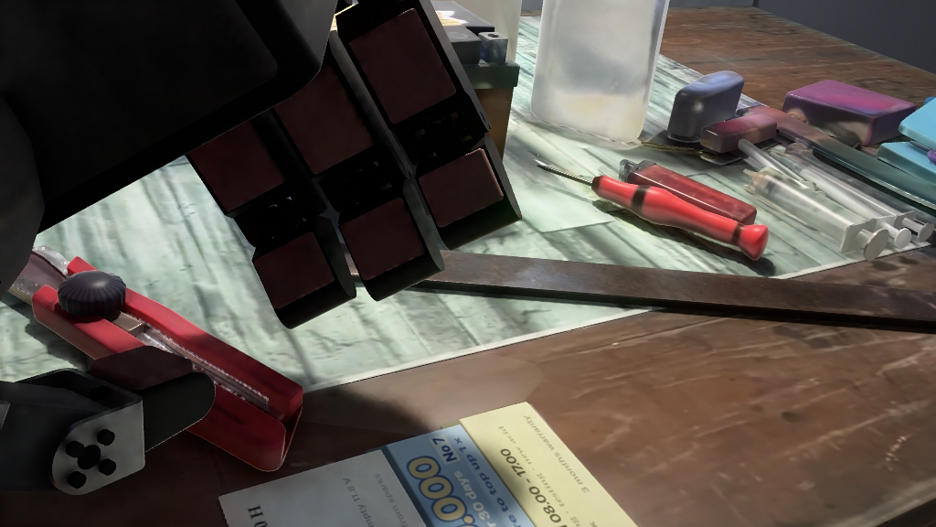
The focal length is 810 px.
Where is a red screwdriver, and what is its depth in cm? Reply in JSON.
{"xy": [642, 199], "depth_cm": 42.6}
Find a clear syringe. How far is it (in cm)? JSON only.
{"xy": [784, 189], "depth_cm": 46.1}
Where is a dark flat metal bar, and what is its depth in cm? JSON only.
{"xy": [783, 296], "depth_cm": 37.7}
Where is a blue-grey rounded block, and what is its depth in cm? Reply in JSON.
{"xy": [723, 94], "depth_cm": 56.3}
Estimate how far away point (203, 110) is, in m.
0.094
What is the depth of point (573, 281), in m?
0.368
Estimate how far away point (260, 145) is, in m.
0.271
